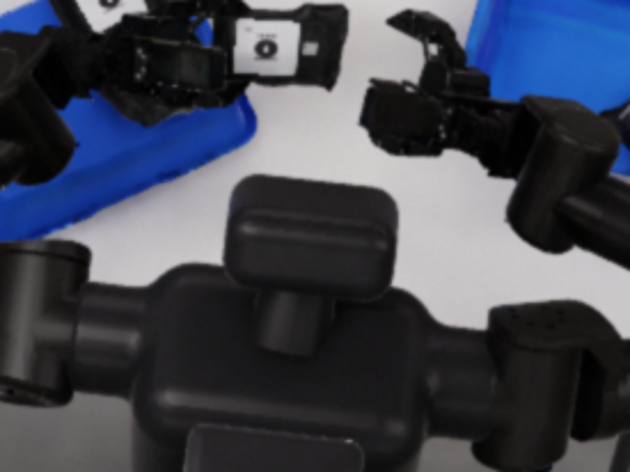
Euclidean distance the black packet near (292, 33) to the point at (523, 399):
0.67m
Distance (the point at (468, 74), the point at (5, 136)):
0.46m
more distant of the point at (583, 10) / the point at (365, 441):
the point at (583, 10)
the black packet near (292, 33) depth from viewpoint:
4.39m
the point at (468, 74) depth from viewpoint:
4.24m
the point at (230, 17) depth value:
4.37m
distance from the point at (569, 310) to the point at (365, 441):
0.23m
